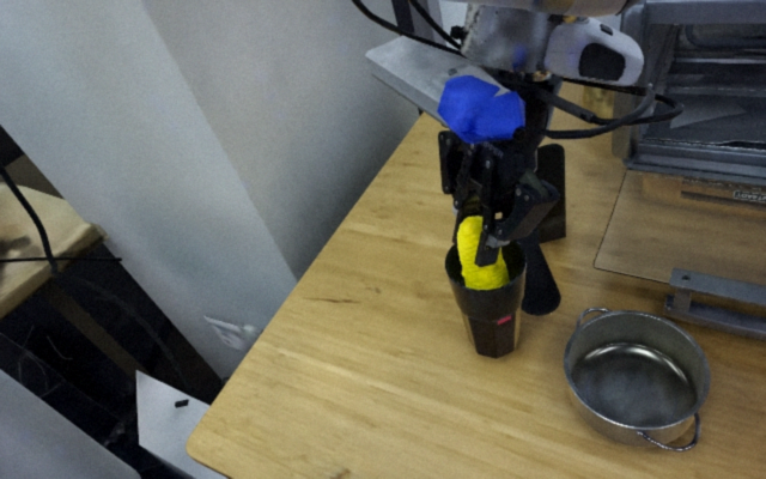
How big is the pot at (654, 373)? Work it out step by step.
True size ≈ 12.6 cm
Edges: (621, 444), (648, 312)
Size in the image = √((648 - 621)² + (444 - 312)²) = 135 px
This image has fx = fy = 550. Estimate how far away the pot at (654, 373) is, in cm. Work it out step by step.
Distance from the camera = focal length × true size / size in the image = 550 × 12.6 / 135 = 51.3 cm
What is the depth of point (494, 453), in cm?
53.7
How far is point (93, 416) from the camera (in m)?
1.767
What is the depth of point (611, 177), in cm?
74.6
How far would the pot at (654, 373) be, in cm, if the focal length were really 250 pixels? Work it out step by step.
Distance from the camera = focal length × true size / size in the image = 250 × 12.6 / 135 = 23.3 cm
